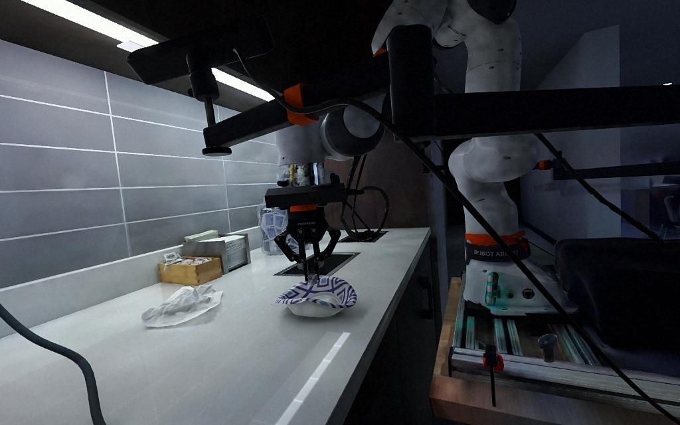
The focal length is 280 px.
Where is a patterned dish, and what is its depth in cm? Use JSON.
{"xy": [340, 296], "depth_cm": 59.5}
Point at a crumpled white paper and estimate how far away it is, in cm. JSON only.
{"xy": [186, 308], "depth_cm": 62.4}
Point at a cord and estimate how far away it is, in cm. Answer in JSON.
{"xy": [83, 363], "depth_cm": 34.9}
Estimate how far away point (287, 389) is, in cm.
35.5
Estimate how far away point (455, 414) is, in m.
0.44
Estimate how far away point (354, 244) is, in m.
1.22
